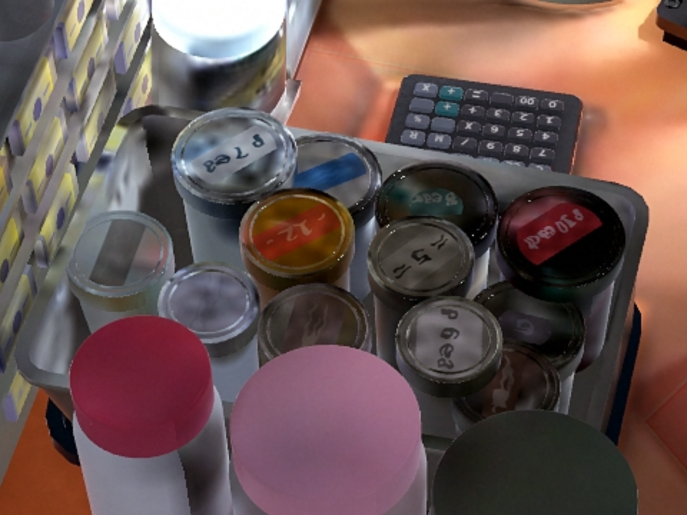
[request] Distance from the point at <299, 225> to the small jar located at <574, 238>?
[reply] 152 mm
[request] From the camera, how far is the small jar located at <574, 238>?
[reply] 1147 mm
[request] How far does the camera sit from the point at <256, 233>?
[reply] 1131 mm
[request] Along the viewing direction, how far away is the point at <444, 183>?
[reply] 1175 mm
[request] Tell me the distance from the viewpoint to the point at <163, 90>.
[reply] 1247 mm
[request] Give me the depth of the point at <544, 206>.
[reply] 1161 mm
